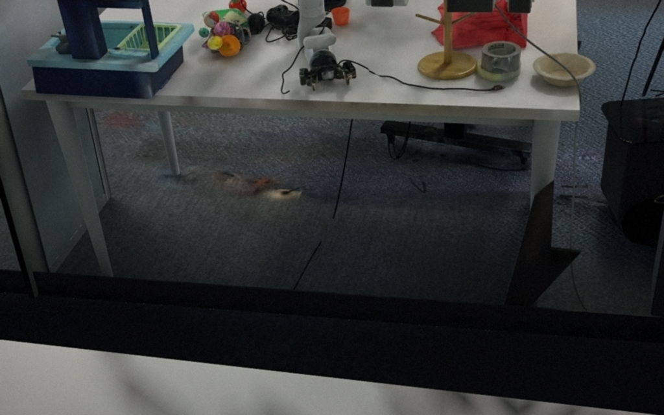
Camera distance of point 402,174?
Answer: The camera is 3.36 m from point 402,174.
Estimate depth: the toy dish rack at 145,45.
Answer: It's 2.59 m away.
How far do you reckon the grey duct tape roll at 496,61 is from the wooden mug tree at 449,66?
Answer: I'd say 0.15 m.
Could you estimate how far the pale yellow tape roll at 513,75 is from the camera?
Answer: It's about 2.34 m away.
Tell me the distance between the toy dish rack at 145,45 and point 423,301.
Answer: Around 1.12 m.
